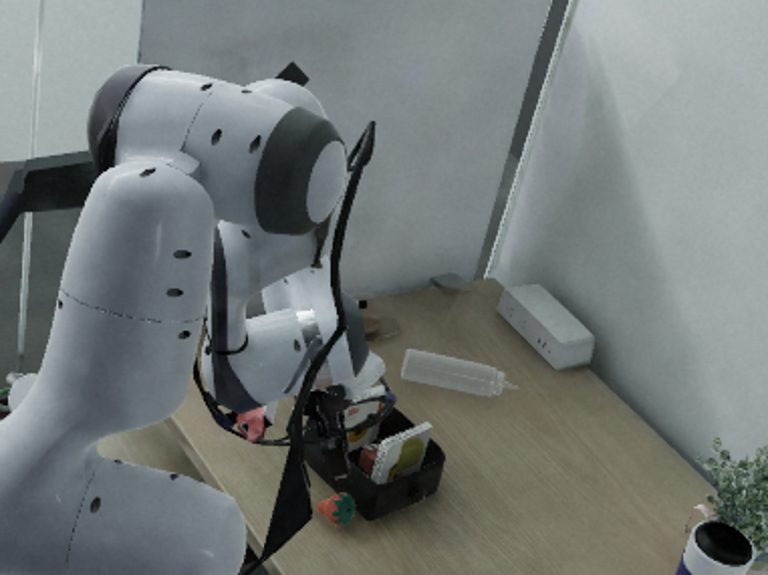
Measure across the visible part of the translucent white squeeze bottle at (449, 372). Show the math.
Actual size ≈ 15.6 cm
Opposite edges: (403, 362), (497, 383)
Size in pixels = √((497 − 403)² + (383 − 362)²) = 96 px
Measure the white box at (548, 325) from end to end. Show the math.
Actual size ≈ 19.5 cm
Opposite edges: (511, 288), (587, 365)
Size in pixels = √((587 − 511)² + (365 − 288)²) = 108 px
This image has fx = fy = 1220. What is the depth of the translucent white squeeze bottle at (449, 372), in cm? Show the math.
Depth = focal length × actual size ÷ size in pixels = 1220 × 15.6 ÷ 96 = 198.2 cm
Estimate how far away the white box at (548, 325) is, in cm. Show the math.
Depth = focal length × actual size ÷ size in pixels = 1220 × 19.5 ÷ 108 = 220.3 cm
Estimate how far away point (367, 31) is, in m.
1.852
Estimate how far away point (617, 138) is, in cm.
204.4
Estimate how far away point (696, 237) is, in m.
1.950
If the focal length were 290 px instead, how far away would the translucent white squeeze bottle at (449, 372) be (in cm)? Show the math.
Depth = focal length × actual size ÷ size in pixels = 290 × 15.6 ÷ 96 = 47.1 cm
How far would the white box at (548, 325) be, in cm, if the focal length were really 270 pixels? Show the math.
Depth = focal length × actual size ÷ size in pixels = 270 × 19.5 ÷ 108 = 48.8 cm
